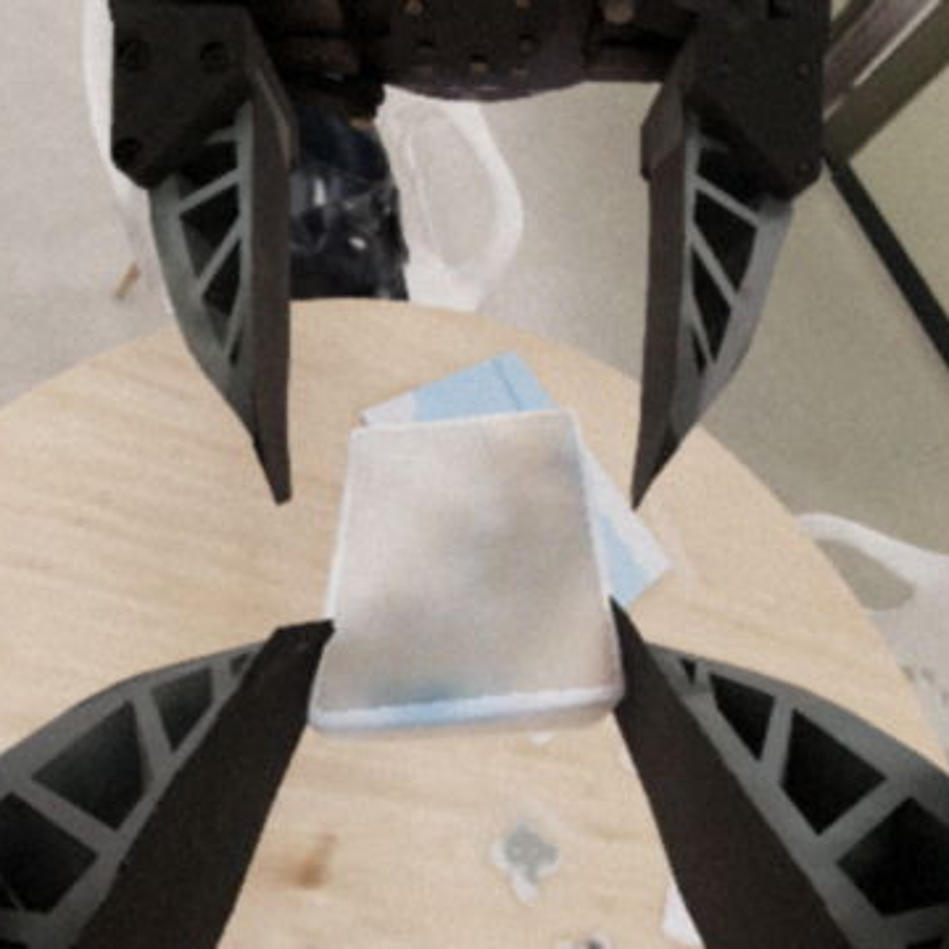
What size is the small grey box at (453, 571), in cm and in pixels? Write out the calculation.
Physical size ≈ 6.3 cm
Endpoints: (440, 419), (469, 740)
Size in the image = √((469 - 440)² + (740 - 419)²) = 322 px
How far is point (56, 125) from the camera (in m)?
1.569
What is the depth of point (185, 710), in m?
0.087
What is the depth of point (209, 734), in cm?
7.2
